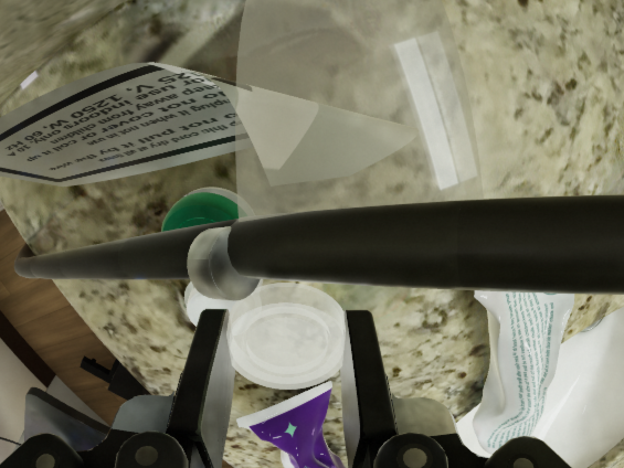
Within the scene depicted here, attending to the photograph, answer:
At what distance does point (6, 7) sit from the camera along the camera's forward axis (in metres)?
0.049

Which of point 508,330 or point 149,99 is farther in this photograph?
point 508,330

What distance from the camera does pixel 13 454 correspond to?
4.0 cm

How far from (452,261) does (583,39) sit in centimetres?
13.8

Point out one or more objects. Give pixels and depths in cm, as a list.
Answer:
- power cord (170, 252): 5.1 cm
- clear plastic tag (385, 112): 3.5 cm

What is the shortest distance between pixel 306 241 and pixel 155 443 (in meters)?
0.043

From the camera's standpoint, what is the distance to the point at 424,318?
0.509 ft

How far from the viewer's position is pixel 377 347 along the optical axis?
75 mm

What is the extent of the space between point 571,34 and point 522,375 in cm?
13.6

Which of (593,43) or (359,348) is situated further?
(593,43)

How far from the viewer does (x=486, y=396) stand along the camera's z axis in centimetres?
16.9

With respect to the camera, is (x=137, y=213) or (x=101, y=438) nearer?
(x=137, y=213)

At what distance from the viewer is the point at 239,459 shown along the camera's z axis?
0.215 metres

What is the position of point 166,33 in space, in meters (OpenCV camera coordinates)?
(-0.046, -0.064, 0.098)

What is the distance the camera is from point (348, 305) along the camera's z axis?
0.150 meters

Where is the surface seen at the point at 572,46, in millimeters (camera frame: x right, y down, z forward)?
(98, -69, 100)

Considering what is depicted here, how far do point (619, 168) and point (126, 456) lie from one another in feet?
0.643

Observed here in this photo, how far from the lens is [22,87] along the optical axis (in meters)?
0.100
